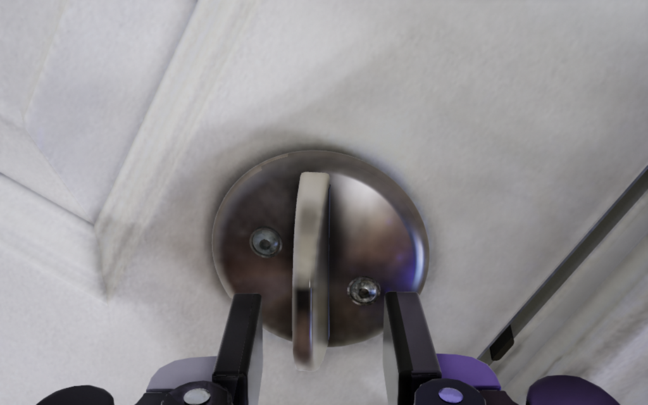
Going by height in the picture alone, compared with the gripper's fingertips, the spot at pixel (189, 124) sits higher.
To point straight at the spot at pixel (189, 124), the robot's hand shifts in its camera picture up.
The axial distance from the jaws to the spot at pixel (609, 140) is 2.0 cm.
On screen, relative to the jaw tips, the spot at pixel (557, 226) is higher.
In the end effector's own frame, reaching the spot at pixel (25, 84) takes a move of 8.4 cm left, 5.2 cm up and 4.0 cm forward.
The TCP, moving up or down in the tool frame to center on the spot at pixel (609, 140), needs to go 4.0 cm up.
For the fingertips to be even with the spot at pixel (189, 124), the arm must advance 3.7 cm.
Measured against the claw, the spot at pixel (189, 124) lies left.
